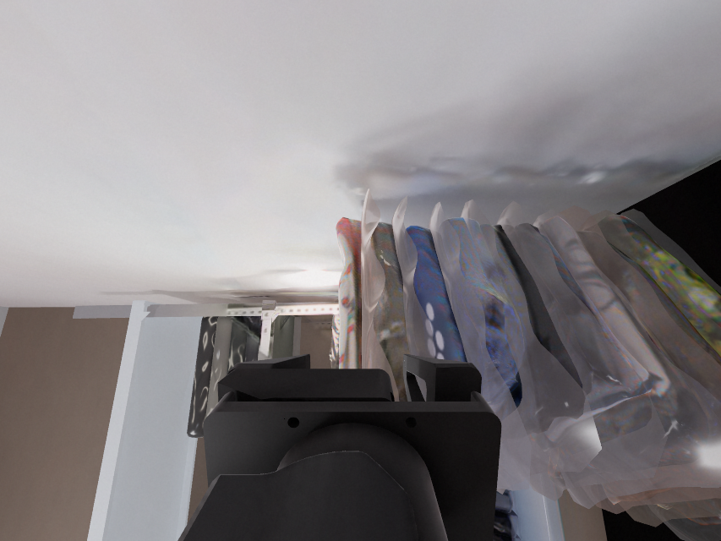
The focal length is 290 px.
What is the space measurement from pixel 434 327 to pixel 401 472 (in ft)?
0.54

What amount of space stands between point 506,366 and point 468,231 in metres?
0.15

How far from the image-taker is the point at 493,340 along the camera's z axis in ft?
0.81

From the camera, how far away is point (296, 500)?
2.57 inches

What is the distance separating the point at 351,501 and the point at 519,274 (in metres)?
0.28

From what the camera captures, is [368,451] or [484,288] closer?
[368,451]

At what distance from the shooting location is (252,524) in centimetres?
6.4

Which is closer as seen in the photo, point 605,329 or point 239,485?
point 239,485

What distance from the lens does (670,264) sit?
27.6 centimetres

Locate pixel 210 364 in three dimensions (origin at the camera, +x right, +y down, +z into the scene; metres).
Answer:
(-0.454, 0.290, 0.885)

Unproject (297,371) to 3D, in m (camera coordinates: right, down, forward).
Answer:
(-0.026, 0.043, 0.124)

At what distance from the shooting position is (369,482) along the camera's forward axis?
0.07 m

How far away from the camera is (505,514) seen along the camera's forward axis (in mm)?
878

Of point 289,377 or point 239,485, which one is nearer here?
point 239,485

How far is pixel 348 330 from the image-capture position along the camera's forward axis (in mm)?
243

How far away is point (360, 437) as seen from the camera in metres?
0.09
